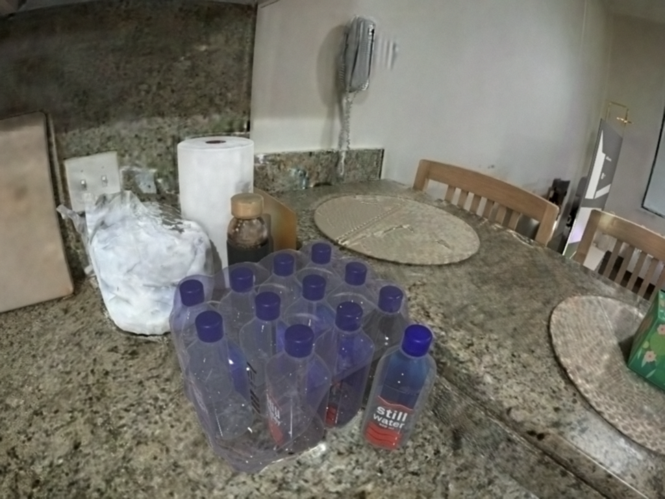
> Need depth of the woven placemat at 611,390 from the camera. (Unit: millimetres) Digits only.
305
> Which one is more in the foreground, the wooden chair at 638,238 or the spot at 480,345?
spot at 480,345
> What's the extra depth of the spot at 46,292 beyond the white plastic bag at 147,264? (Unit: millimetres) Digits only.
79
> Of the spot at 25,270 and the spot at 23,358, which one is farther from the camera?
spot at 25,270
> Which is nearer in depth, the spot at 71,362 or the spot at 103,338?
spot at 71,362
